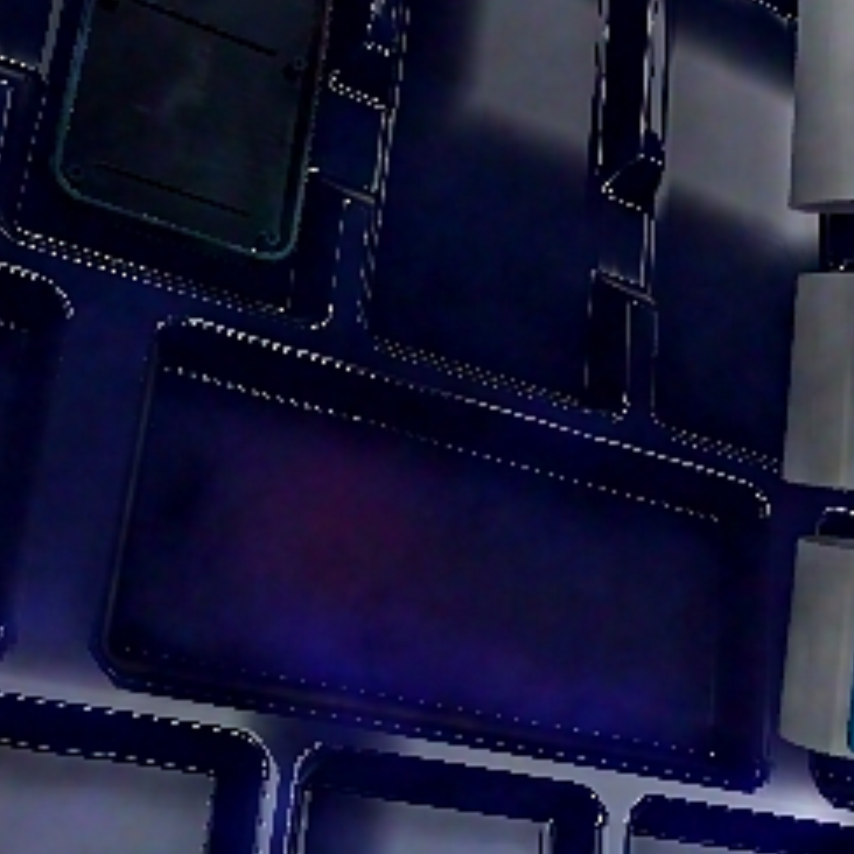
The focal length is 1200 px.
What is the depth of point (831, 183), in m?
0.128
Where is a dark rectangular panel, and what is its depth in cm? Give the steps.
Position in the image: (180, 47)
Opposite edges: (84, 9), (324, 46)
Size in pixels = √((324 - 84)² + (46 - 9)²) = 243 px
True size ≈ 5.4 cm
Distance from the camera = focal length × true size / size in pixels = 1200 × 5.4 / 243 = 26.7 cm
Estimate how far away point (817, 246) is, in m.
0.338
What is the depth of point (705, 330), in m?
0.312
